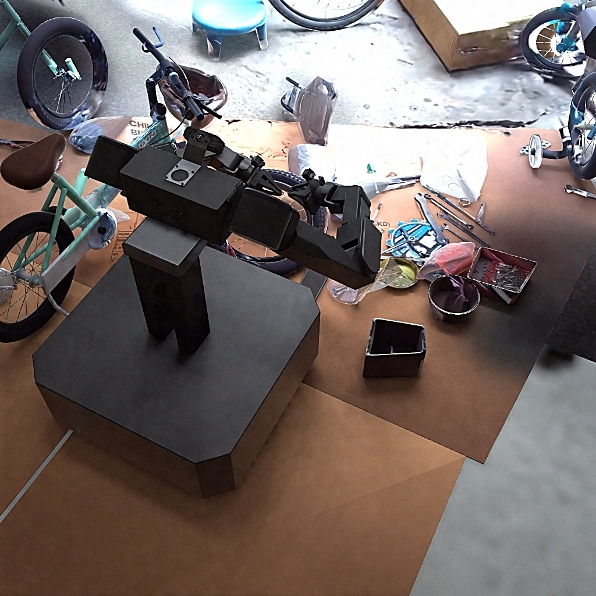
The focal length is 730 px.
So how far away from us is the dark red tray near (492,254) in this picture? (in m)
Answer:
It's about 2.40 m away.
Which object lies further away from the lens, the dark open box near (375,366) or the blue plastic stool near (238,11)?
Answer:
The blue plastic stool sits farther back.
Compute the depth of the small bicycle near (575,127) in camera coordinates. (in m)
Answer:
Looks like 2.58 m.
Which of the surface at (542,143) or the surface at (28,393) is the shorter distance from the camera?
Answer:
That's the surface at (28,393).
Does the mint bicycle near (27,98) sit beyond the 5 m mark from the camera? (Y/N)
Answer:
N
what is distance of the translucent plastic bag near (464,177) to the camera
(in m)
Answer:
It's roughly 2.60 m from the lens.
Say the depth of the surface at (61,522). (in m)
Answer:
Its depth is about 1.89 m.
